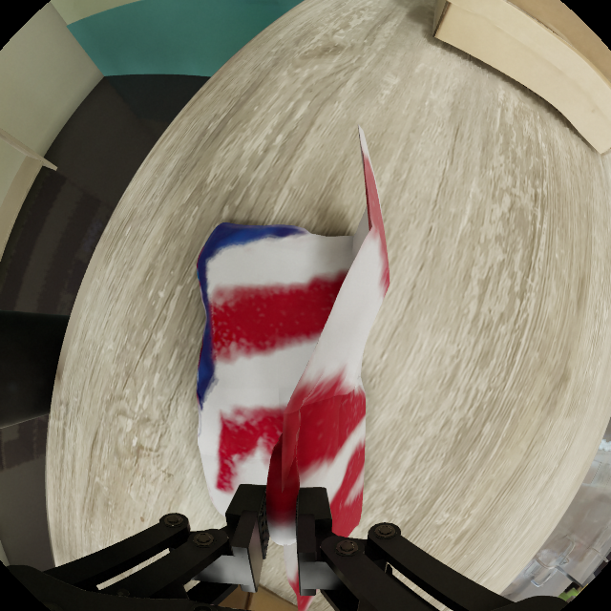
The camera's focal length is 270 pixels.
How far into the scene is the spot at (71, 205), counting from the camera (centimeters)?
111.2 cm.

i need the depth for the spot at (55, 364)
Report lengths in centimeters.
20.9 cm.

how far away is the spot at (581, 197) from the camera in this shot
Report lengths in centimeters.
19.4 cm.

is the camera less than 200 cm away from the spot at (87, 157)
Yes.

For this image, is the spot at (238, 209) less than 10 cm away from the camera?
No.

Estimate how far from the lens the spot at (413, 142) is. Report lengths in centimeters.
19.5 cm.

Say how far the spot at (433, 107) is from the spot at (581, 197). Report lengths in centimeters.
22.2 cm.

